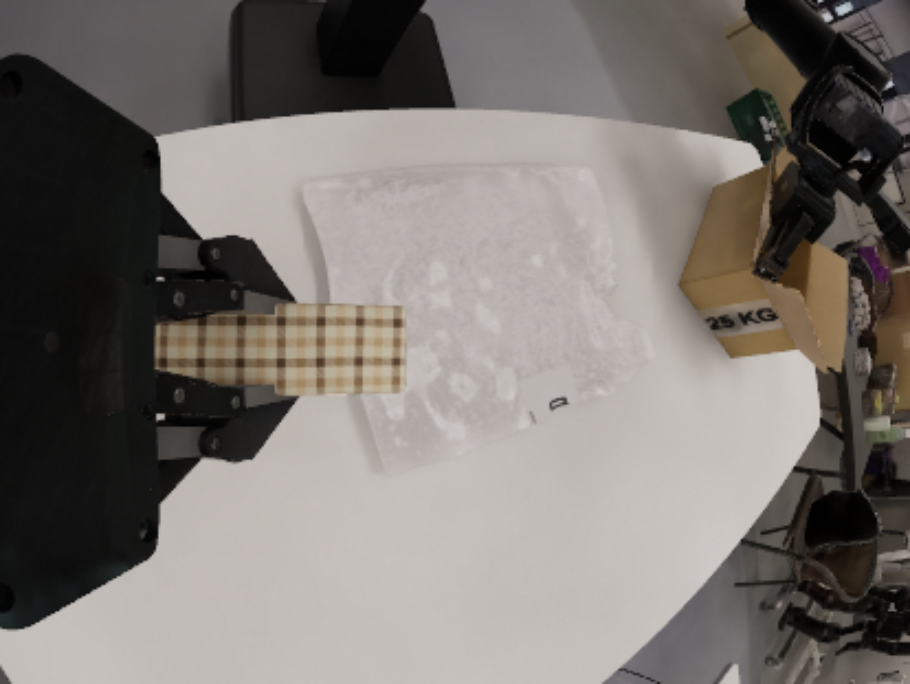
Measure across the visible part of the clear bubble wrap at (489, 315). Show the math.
Actual size: about 21.0 cm
Endpoints: (441, 165), (525, 428)
Size in pixels = sqrt((525 - 441)^2 + (428 - 165)^2) = 276 px
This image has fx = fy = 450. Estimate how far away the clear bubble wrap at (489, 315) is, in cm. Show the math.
Distance = focal length * actual size / size in pixels = 450 * 21.0 / 276 = 34.2 cm
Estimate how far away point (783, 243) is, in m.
0.365
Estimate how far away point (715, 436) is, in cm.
50.3
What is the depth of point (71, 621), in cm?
16.0
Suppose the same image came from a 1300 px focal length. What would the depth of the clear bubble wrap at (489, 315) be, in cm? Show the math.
Distance = focal length * actual size / size in pixels = 1300 * 21.0 / 276 = 98.9 cm
